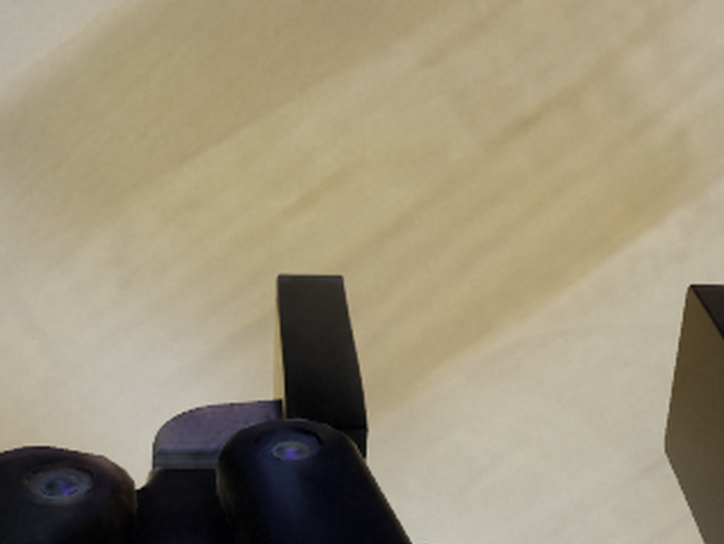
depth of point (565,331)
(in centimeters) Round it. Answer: Somewhere near 26 centimeters.
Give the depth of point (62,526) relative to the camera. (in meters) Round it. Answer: 0.12 meters from the camera.
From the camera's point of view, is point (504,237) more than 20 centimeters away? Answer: yes
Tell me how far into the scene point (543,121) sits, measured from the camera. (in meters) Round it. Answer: It's roughly 0.25 meters from the lens.
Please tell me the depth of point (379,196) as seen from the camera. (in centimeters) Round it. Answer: Close to 25 centimeters.
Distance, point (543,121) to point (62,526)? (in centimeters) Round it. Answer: ~15 centimeters
